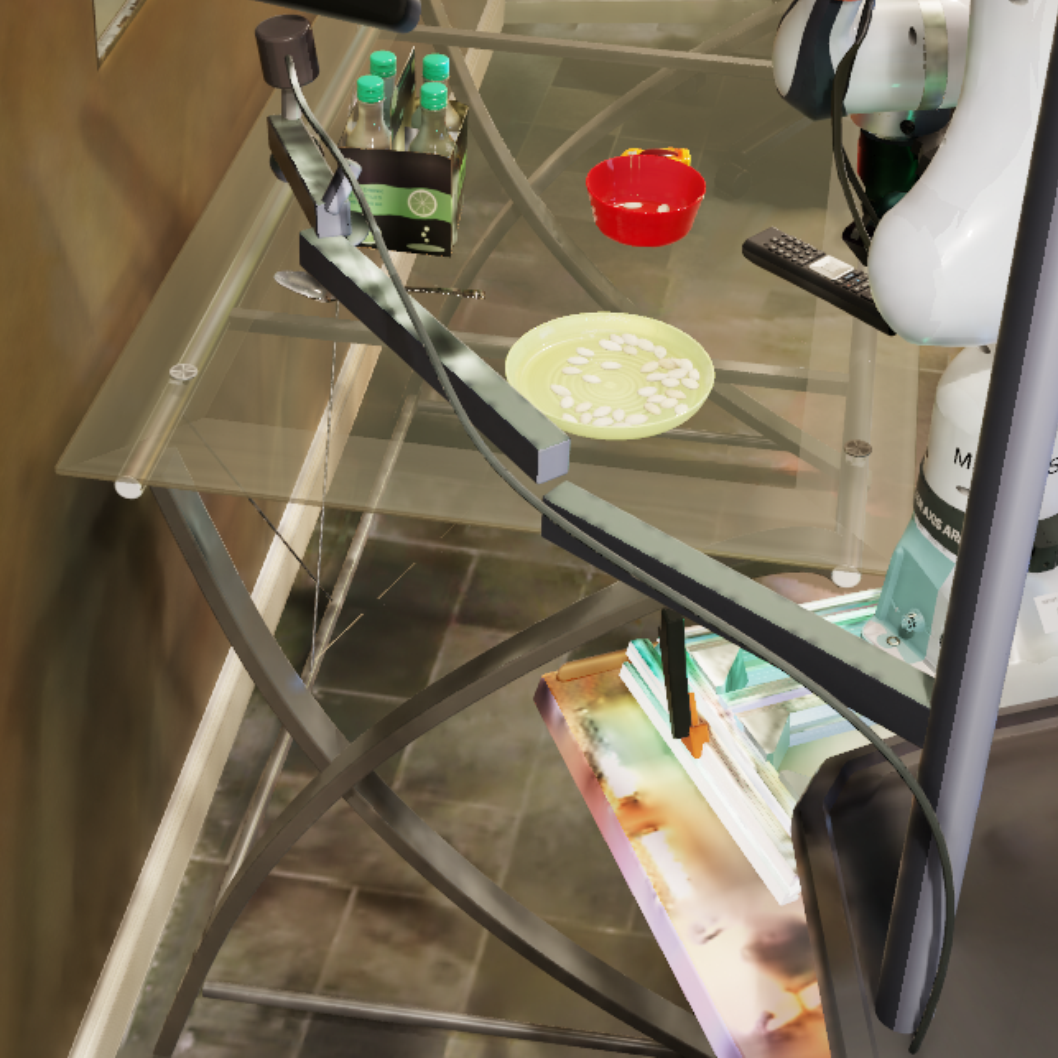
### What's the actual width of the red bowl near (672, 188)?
0.4 ft.

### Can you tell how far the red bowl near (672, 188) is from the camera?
7.3 ft.

